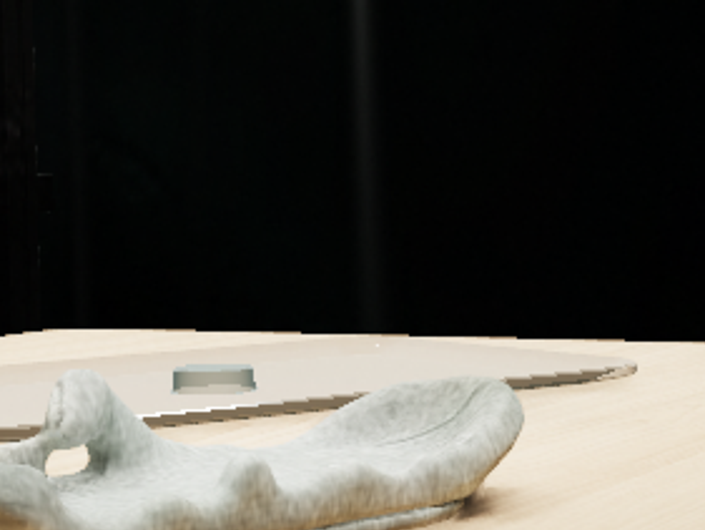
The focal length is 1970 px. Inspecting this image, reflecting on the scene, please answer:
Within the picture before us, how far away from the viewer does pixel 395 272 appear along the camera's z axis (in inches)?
83.50

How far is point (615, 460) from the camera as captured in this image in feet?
1.900

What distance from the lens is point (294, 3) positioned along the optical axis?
2233 millimetres

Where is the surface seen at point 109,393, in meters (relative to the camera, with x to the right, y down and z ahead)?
(-0.059, 0.031, 0.471)

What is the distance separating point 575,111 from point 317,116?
13.42 inches

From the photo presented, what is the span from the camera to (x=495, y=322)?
206.8 centimetres

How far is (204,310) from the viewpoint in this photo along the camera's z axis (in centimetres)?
228.7

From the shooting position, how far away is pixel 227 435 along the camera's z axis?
0.651m

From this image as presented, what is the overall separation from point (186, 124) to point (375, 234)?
0.968ft

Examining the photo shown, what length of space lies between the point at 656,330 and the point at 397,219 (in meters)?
0.312

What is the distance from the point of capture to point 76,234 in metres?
2.267

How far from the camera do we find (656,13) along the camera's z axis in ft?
6.382

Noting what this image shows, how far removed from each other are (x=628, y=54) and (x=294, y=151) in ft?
1.450

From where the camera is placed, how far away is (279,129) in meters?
2.242

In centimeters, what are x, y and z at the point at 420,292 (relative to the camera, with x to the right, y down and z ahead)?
(7.1, 2.9, 209.8)

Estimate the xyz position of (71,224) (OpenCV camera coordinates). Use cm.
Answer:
(-32.5, -4.6, 225.7)
